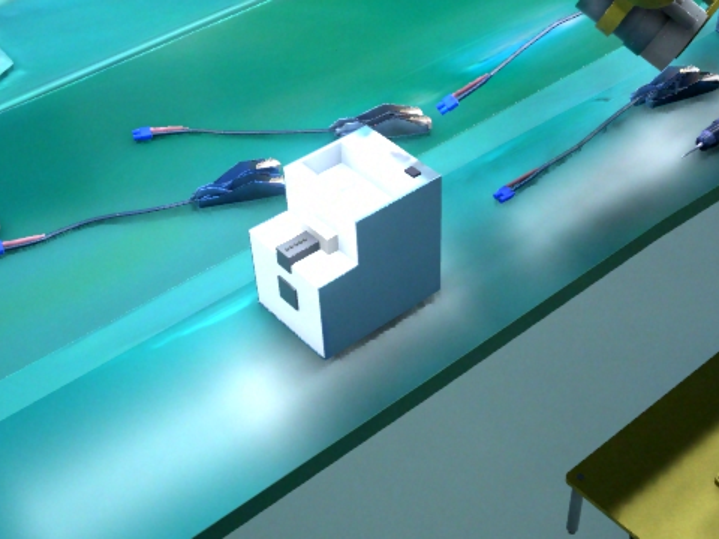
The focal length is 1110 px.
Input: I'd like the distance from the camera to the spot at [355, 307]. Report lengths in metres.
Output: 1.22 metres
Input: What's the camera's distance to the spot at [439, 268]? Report lengths in metres.
Output: 1.28 metres
Input: How far is it from the spot at [539, 171] over to the spot at [352, 313]? Report lengths in metres.
Output: 0.39 metres
Input: What depth would a depth sensor at the camera report for the spot at [682, 409]? Report lengths in metres.
Output: 1.80 metres
Input: whats closer to the camera the spot at [716, 3] or the spot at [403, 122]
Output: the spot at [716, 3]
Input: Which one's nearer, the spot at [352, 313] or the spot at [539, 171]?
Output: the spot at [352, 313]
